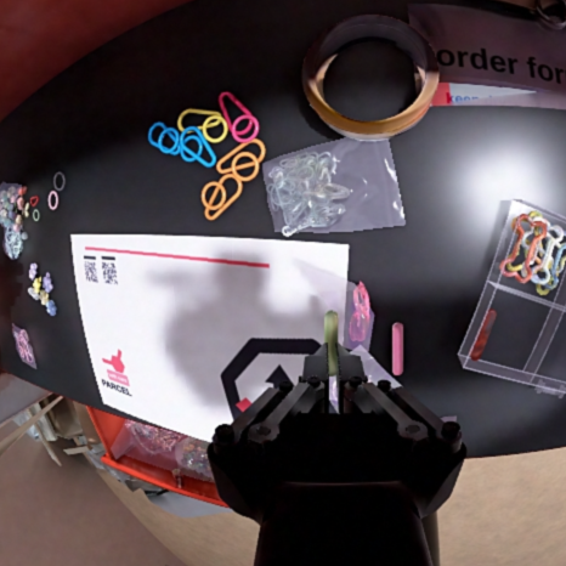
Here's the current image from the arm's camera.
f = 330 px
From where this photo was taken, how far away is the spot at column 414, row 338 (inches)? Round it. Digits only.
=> 10
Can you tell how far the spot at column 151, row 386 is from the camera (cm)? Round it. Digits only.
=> 36
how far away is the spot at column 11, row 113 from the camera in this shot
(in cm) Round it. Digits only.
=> 35
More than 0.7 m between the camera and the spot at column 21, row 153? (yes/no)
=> no
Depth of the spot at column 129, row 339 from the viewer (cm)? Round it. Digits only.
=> 35
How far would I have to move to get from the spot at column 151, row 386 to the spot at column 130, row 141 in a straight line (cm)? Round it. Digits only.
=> 27
